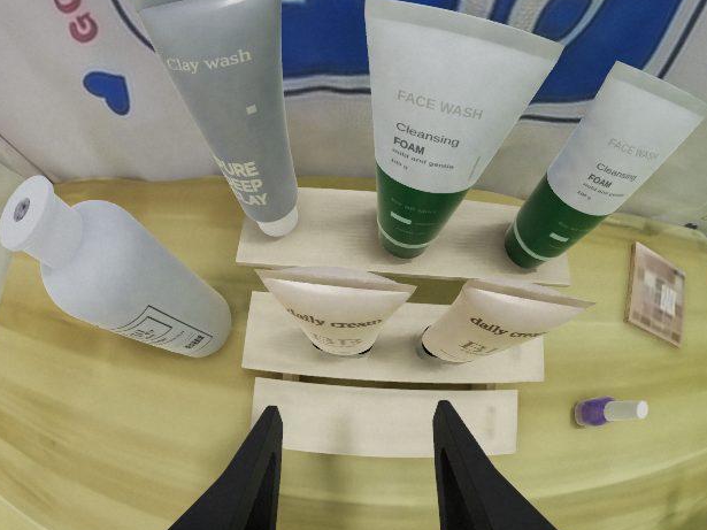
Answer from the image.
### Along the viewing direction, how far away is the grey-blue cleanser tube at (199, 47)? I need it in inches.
It's about 3.0 in away.

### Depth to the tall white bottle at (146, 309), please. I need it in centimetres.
I'd say 16.4 cm.

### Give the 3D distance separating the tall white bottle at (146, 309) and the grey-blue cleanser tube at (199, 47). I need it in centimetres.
Estimated: 13.8 cm.

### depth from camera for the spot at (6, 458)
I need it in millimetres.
The depth is 221 mm.

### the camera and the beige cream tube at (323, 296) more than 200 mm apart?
nope

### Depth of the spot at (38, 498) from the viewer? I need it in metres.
Approximately 0.211 m.

